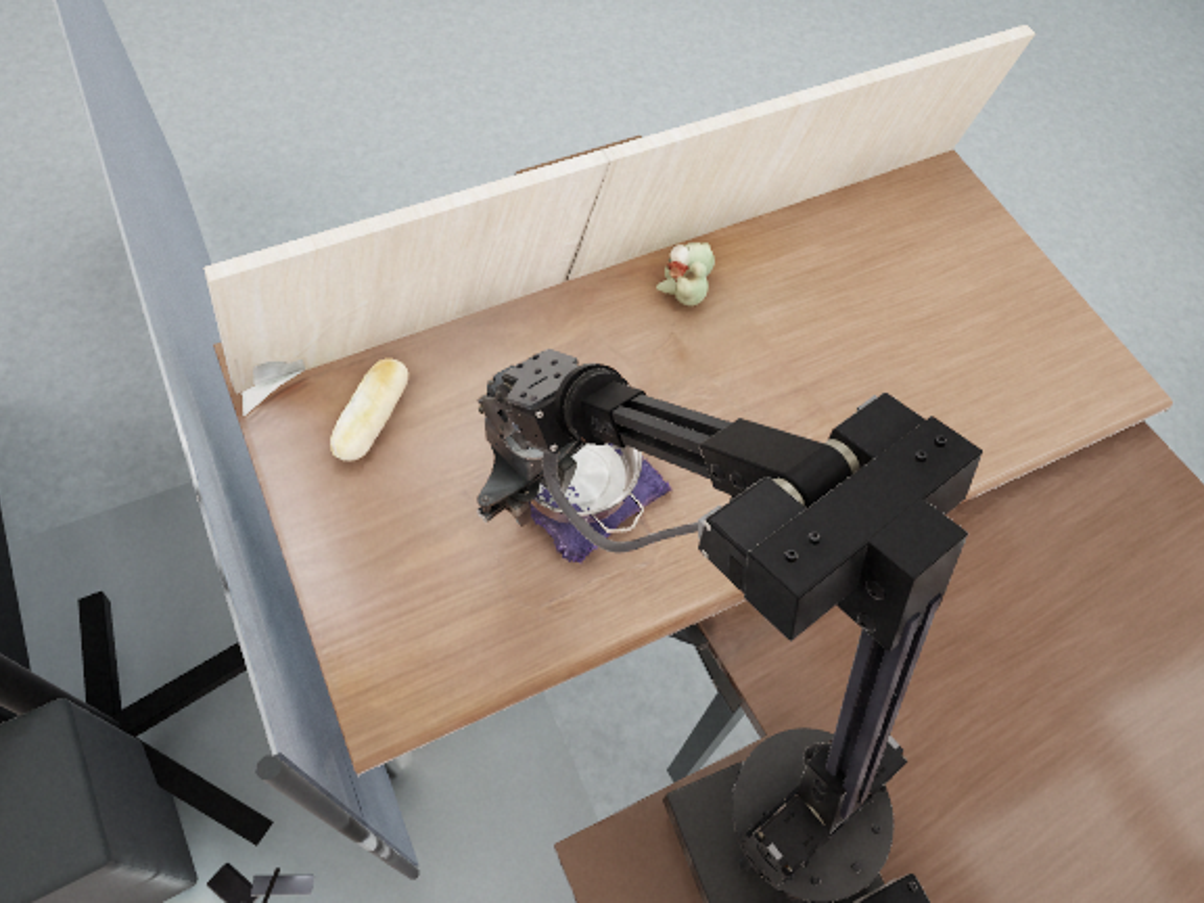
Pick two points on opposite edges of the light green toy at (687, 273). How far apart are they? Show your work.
Actual span ≈ 5.9 cm
Opposite edges: (677, 300), (700, 244)
Apparent span = √((700 − 677)² + (300 − 244)²) = 61 px
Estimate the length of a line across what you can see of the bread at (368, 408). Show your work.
Actual span ≈ 9.9 cm
Opposite edges: (340, 457), (397, 361)
Apparent span = √((397 − 340)² + (457 − 361)²) = 112 px
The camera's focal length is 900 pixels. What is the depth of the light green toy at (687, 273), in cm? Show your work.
Distance = focal length × actual span ÷ apparent span = 900 × 5.9 ÷ 61 = 87.0 cm
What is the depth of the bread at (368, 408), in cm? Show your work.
Distance = focal length × actual span ÷ apparent span = 900 × 9.9 ÷ 112 = 79.6 cm
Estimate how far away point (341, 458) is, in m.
0.739
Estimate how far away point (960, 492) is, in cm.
37.0
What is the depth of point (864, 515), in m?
0.339
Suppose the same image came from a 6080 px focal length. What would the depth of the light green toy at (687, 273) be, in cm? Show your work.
Distance = focal length × actual span ÷ apparent span = 6080 × 5.9 ÷ 61 = 588.1 cm
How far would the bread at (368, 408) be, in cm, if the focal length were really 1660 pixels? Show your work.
Distance = focal length × actual span ÷ apparent span = 1660 × 9.9 ÷ 112 = 146.7 cm
